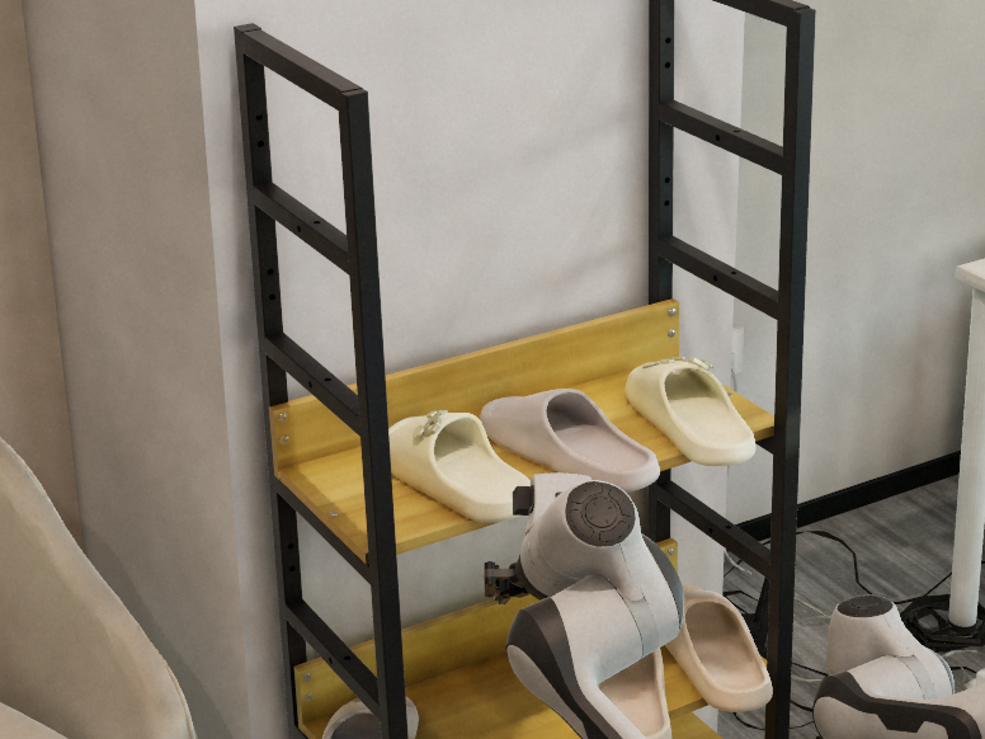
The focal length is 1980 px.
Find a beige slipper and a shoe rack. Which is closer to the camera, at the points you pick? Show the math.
Beige slipper: pixel (705, 644), depth ≈ 263.9 cm
Shoe rack: pixel (386, 516), depth ≈ 215.7 cm
Depths: 215.7 < 263.9
Closer: shoe rack
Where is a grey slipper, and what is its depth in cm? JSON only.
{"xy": [561, 434], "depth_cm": 241.2}
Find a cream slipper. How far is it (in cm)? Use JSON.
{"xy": [429, 461], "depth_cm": 229.8}
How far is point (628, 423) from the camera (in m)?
2.476
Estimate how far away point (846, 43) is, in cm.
352.9
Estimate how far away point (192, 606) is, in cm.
266.3
